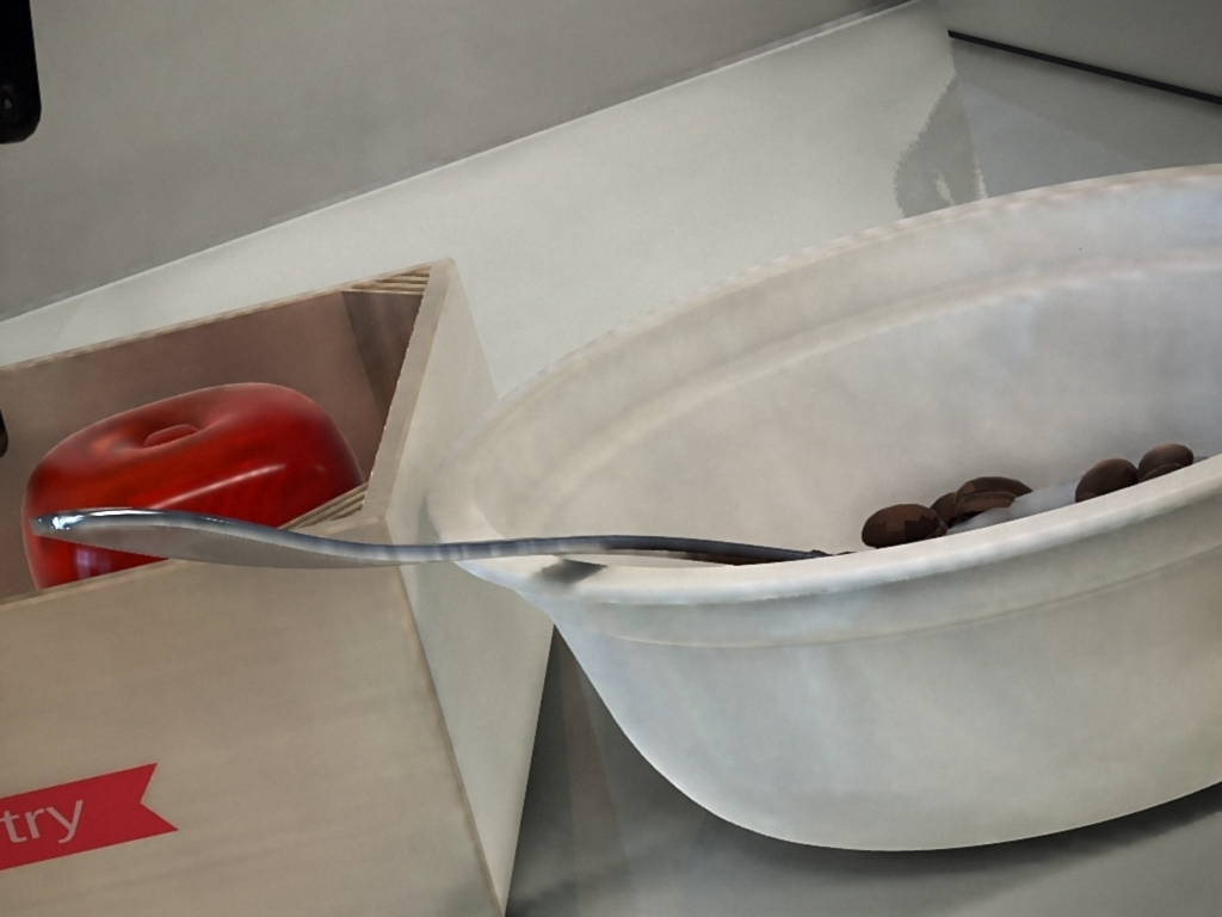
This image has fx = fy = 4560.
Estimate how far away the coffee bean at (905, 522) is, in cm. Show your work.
Physical span ≈ 1.2 cm
Edge pixels: (861, 531), (939, 517)
Span in pixels = √((939 - 861)² + (531 - 517)²) = 79 px
Distance from the camera = focal length × physical span / span in pixels = 4560 × 1.2 / 79 = 69.3 cm
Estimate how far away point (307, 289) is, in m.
0.974
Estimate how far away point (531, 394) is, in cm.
65.6
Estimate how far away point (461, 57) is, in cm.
104.8
